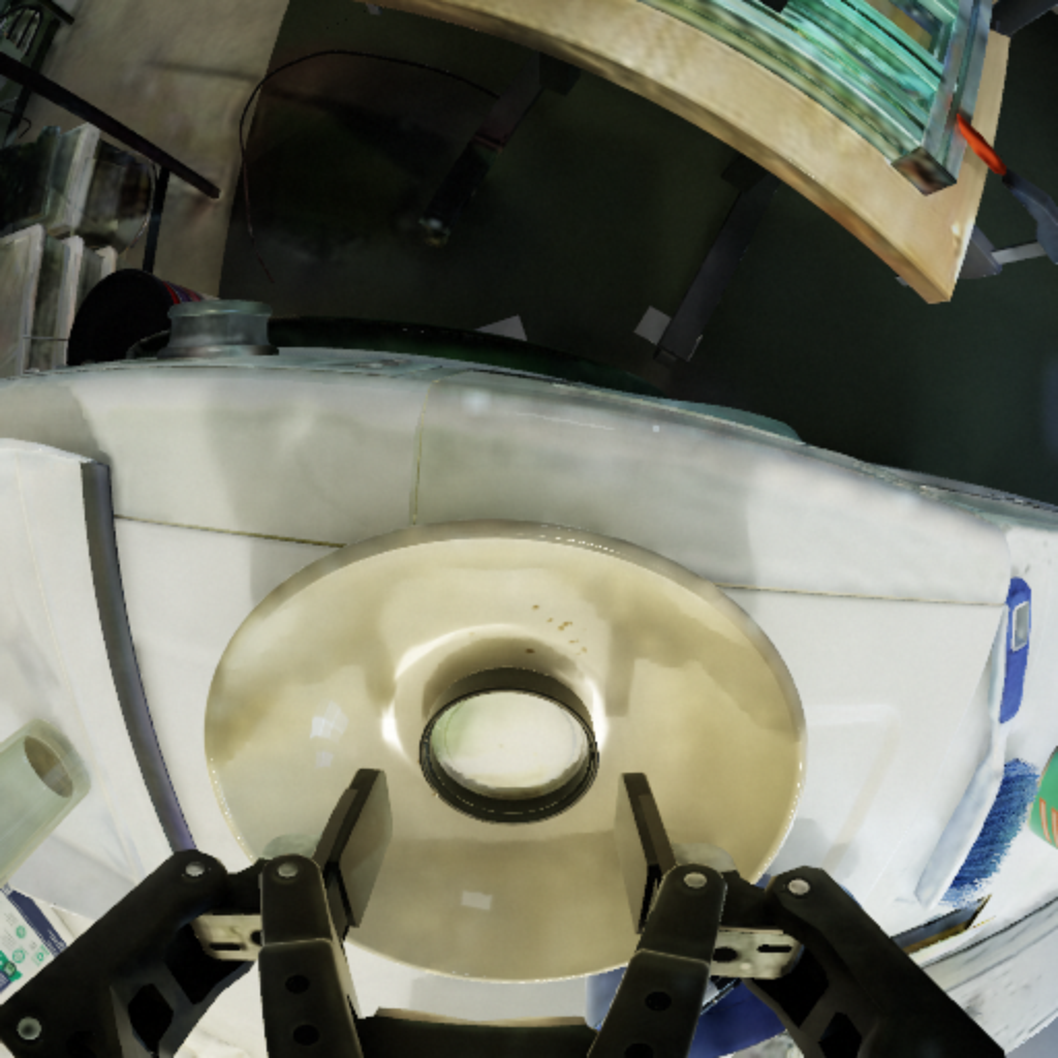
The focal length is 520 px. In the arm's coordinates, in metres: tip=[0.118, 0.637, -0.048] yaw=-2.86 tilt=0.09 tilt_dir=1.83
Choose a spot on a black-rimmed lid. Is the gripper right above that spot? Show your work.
Black-rimmed lid: at (490, 771)
Where the gripper would land: (504, 749)
Gap right in the image ≈ -0.004 m
Gap up in the image ≈ -0.008 m
Image right, in the arm's axes = (cos(yaw), sin(yaw)) = (cos(-2.86), sin(-2.86)) = (-0.961, -0.278)
Image up, in the arm's axes = (-sin(yaw), cos(yaw)) = (0.278, -0.961)
Move = gap right · image right + gap up · image up = -0.004 · (-0.961, -0.278) + (-0.008) · (0.278, -0.961) = (0.002, 0.009) m
New position = tip + move = (0.118, 0.637) + (0.002, 0.009) = (0.120, 0.646) m
Distance to move = √(0.002² + 0.009²) = 0.009 m
Lined up (within 0.02 m)? 0.009 < 0.02, so yes
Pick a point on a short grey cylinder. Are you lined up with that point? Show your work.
Short grey cylinder: at (189, 325)
Where the gripper would land: (504, 749)
Gap right in the image ≈ -0.136 m
Gap up in the image ≈ 0.140 m
Image right, in the arm's axes = (cos(yaw), sin(yaw)) = (cos(-2.86), sin(-2.86)) = (-0.961, -0.278)
Image up, in the arm's axes = (-sin(yaw), cos(yaw)) = (0.278, -0.961)
Move = gap right · image right + gap up · image up = -0.136 · (-0.961, -0.278) + 0.140 · (0.278, -0.961) = (0.170, -0.097) m
New position = tip + move = (0.118, 0.637) + (0.170, -0.097) = (0.288, 0.540) m
Distance to move = √(0.170² + (-0.097)²) = 0.196 m
Lined up (within 0.02 m)? 0.196 ≥ 0.02, so no
